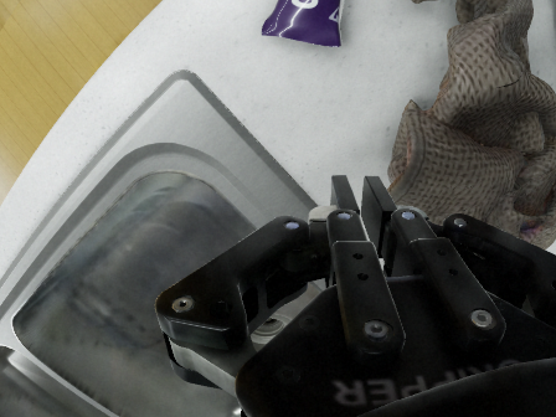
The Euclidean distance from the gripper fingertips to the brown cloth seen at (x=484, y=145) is 10.4 centimetres.
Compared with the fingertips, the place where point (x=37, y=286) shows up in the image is lower.
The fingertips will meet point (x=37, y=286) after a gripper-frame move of 28.8 centimetres left, 14.7 centimetres down and 8.3 centimetres forward.
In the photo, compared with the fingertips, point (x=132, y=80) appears higher.
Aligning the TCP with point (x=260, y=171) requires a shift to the left.
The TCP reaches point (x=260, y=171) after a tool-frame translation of 5.0 centimetres left, 2.0 centimetres down and 8.1 centimetres forward.
